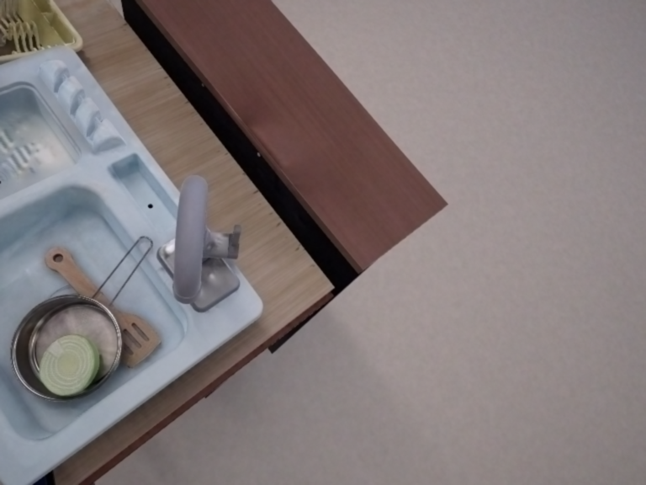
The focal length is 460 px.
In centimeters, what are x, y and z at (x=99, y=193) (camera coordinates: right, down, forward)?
(-23.5, -5.2, 48.2)

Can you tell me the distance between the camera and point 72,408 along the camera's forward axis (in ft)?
1.493

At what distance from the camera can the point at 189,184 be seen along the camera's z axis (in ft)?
1.041

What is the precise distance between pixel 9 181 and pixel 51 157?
51 millimetres

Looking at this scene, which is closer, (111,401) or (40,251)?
(111,401)

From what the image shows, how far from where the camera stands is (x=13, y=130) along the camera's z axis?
1.759 ft

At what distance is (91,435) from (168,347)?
116 mm

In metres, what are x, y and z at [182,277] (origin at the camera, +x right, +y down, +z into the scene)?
(-0.095, 0.023, 0.308)

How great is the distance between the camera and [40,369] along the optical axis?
430mm

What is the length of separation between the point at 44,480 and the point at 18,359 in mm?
119

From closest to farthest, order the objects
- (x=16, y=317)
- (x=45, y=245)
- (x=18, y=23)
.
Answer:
(x=16, y=317) < (x=45, y=245) < (x=18, y=23)

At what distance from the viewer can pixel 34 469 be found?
0.384 metres

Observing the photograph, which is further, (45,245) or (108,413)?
(45,245)

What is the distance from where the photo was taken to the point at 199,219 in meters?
0.305

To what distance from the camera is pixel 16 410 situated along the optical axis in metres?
0.418

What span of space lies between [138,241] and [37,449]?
20.2 centimetres

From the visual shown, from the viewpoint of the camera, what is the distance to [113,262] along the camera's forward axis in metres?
0.515
